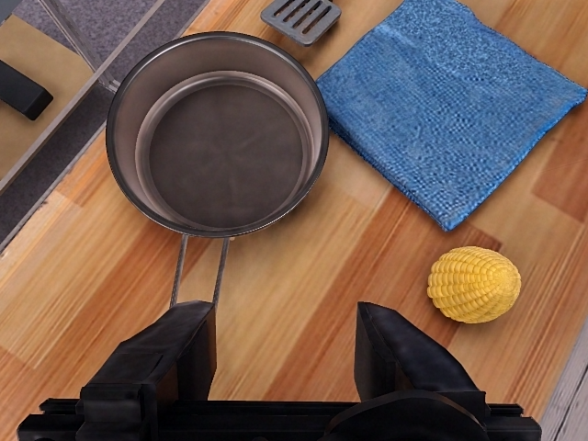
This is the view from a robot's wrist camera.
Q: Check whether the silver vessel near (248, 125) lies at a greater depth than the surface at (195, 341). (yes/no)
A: Yes.
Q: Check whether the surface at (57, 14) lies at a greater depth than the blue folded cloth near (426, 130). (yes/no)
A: Yes.
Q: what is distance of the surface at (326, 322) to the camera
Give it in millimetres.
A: 191 mm.
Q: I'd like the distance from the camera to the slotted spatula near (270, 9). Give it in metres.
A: 0.213 m.
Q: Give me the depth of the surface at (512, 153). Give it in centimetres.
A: 20.6 cm.
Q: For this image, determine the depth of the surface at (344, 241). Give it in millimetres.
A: 200 mm.
